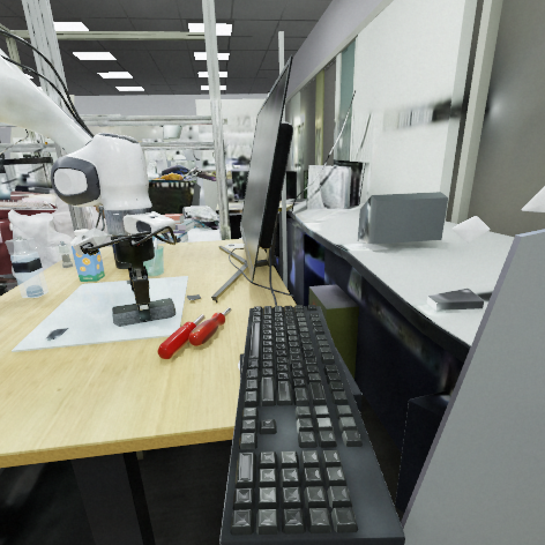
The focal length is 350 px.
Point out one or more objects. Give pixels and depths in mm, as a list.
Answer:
- computer monitor (264, 237): 856 mm
- red screwdriver (184, 331): 627 mm
- black keyboard (315, 500): 259 mm
- black block (158, 313): 736 mm

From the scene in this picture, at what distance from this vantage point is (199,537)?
1011 mm

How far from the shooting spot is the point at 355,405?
0.38m

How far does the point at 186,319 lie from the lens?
2.459ft

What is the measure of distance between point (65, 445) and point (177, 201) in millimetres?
2056

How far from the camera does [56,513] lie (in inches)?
43.20

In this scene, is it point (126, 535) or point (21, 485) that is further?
point (21, 485)

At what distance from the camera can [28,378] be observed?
542 millimetres

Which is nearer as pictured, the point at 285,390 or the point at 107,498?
the point at 285,390

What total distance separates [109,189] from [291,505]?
1.947ft

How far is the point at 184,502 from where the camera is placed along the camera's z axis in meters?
1.12

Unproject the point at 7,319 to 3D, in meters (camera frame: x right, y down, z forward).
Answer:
(-0.597, 0.108, 0.775)

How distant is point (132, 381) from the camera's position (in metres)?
0.53

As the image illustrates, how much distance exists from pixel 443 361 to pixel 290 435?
33.34 inches

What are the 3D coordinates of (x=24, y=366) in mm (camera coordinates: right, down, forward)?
(-419, 161, 577)

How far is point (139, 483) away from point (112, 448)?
10.00 inches

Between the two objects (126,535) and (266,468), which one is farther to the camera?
(126,535)

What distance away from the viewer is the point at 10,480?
1226mm
